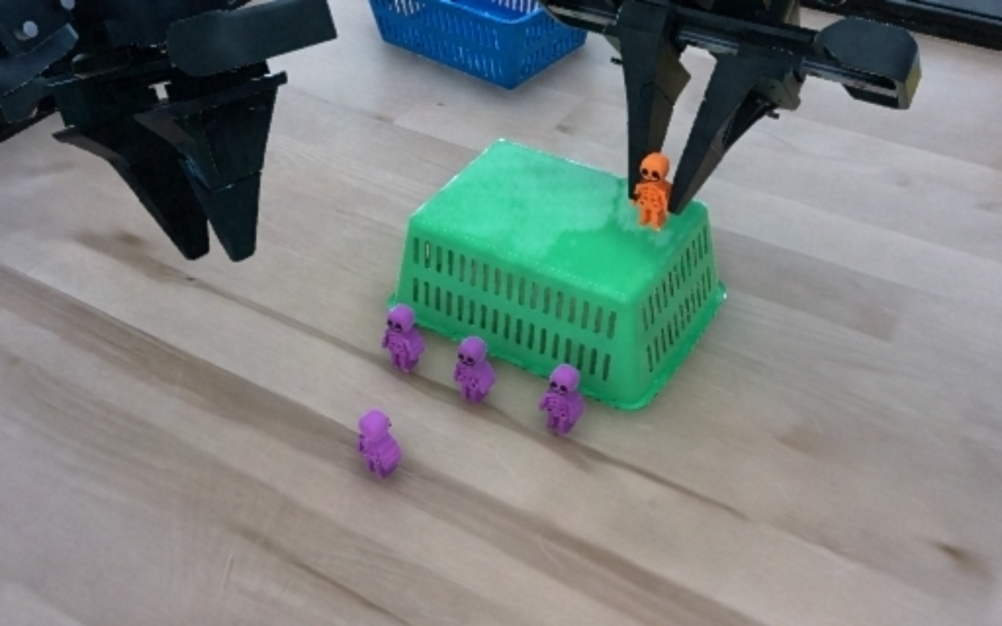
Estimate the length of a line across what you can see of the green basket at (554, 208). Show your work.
True span ≈ 16.0 cm
Edge pixels: (423, 206), (708, 326)
Apparent span = √((708 - 423)² + (326 - 206)²) = 309 px
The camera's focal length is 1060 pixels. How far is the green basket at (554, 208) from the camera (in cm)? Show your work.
Depth = focal length × true span / apparent span = 1060 × 16.0 / 309 = 54.9 cm
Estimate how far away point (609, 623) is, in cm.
42.4
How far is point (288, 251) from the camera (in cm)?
61.1
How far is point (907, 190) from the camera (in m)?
0.644
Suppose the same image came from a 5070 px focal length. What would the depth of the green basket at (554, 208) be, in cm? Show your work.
Depth = focal length × true span / apparent span = 5070 × 16.0 / 309 = 262.5 cm
